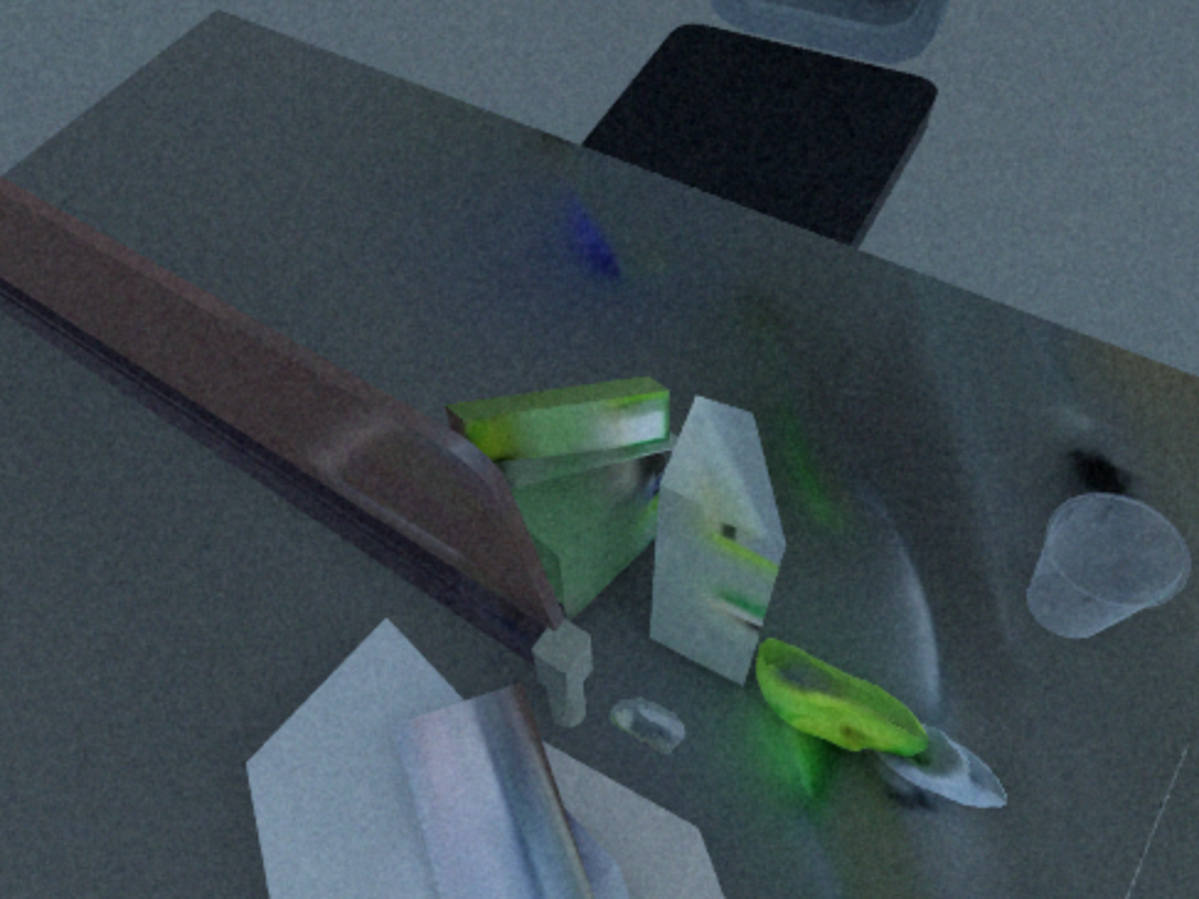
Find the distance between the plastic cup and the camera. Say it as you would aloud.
sixty-nine centimetres
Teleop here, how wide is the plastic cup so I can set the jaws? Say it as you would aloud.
twelve centimetres
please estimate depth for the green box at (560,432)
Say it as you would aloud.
seventy-two centimetres
